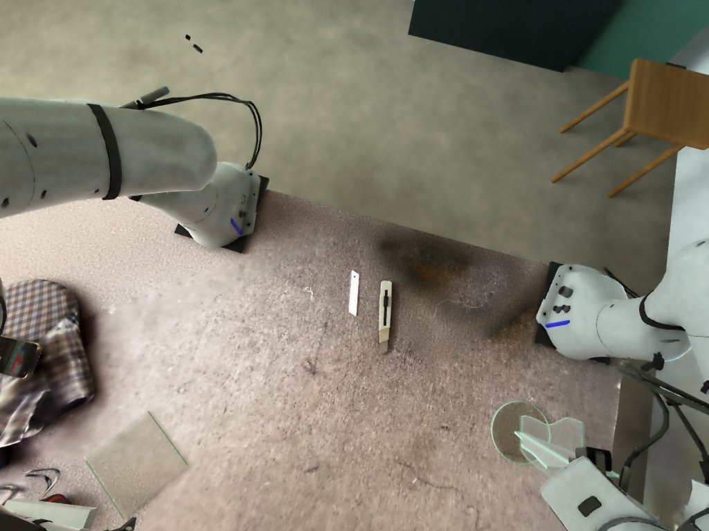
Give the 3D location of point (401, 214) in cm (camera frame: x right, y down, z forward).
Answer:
(23.8, -26.0, 165.8)

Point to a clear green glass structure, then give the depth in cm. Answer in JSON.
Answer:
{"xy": [545, 444], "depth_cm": 62.8}

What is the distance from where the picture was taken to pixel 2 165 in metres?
0.275

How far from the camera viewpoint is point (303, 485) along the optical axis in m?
0.699

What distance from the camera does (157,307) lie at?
766mm

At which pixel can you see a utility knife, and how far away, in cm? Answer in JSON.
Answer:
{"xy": [384, 333], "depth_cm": 75.4}

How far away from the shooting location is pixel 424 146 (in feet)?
5.679

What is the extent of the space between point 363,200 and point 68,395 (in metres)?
1.325

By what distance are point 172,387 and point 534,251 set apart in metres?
1.628

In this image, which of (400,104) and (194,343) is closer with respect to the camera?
(194,343)

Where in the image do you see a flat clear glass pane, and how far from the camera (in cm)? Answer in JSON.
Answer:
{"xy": [131, 469], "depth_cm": 69.6}

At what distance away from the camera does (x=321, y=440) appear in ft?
2.349

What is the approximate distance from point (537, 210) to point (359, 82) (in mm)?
1179

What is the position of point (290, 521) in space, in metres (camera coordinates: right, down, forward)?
(-0.135, 0.541, 0.686)

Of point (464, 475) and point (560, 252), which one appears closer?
point (464, 475)

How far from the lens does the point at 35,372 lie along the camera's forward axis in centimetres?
68.3

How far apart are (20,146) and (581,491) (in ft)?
2.058

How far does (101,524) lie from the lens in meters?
0.680

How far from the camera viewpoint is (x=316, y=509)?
69.1 centimetres
